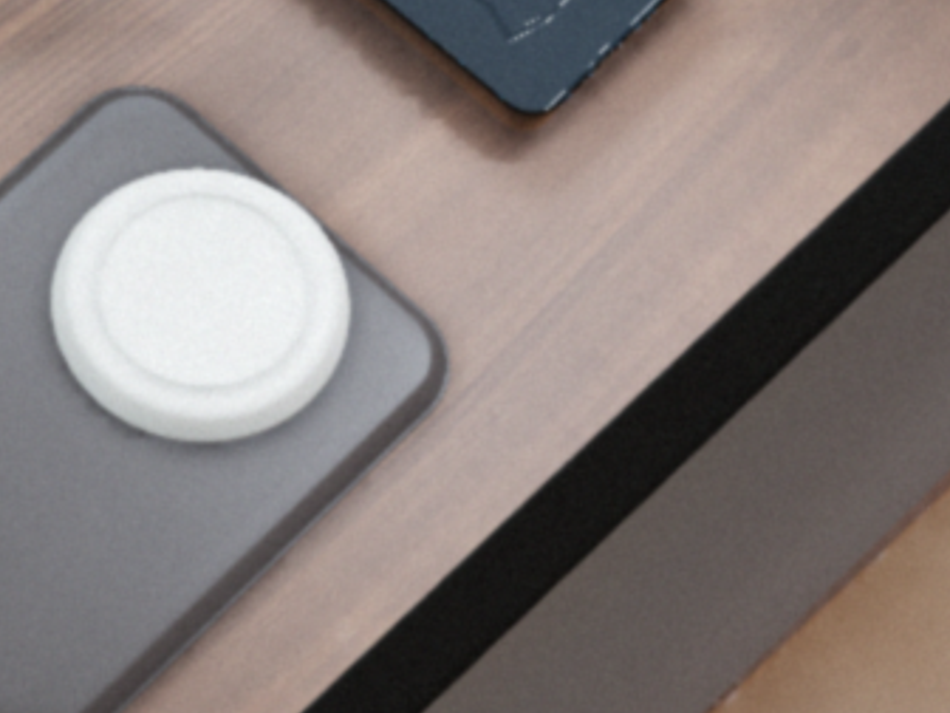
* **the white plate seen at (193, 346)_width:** 0.2 m.
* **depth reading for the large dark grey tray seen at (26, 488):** 3.0 m.
